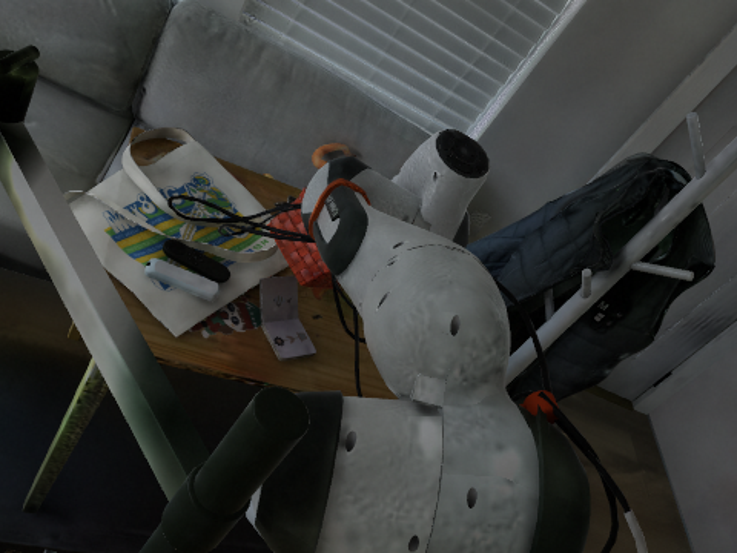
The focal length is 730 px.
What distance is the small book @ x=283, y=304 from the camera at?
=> 1.18 m
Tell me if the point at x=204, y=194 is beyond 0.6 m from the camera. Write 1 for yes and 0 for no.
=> 1
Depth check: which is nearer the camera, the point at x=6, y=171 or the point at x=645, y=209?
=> the point at x=6, y=171
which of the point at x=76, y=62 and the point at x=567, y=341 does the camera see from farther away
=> the point at x=76, y=62
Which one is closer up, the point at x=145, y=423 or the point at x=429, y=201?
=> the point at x=145, y=423
